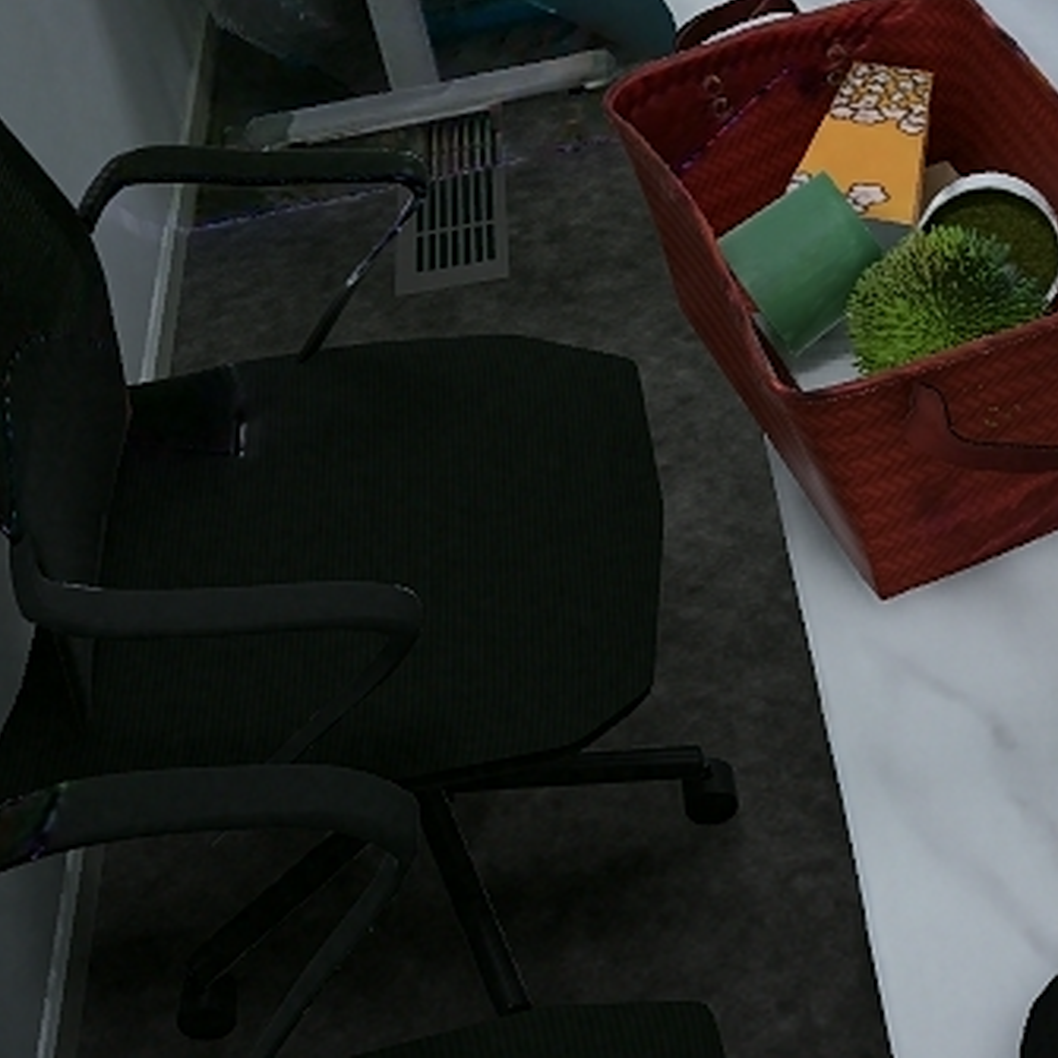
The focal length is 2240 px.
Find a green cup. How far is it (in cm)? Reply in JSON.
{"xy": [822, 238], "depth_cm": 128.7}
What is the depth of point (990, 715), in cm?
122.9
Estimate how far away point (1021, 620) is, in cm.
127.8
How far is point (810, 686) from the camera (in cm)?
219.7
